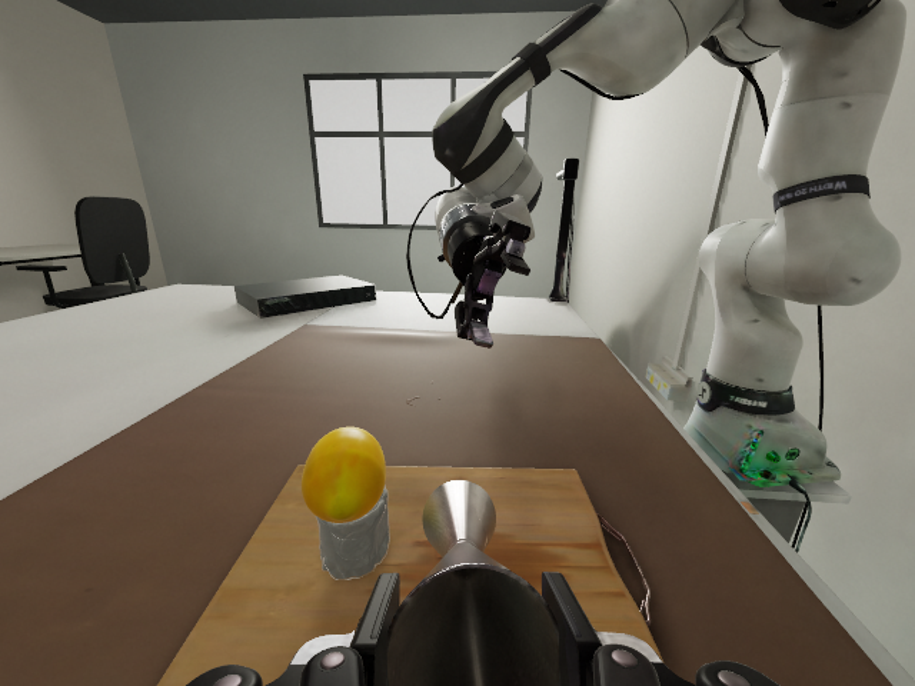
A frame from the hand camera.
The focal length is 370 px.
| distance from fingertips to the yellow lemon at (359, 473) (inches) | 6.6 |
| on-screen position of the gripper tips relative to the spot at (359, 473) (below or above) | below |
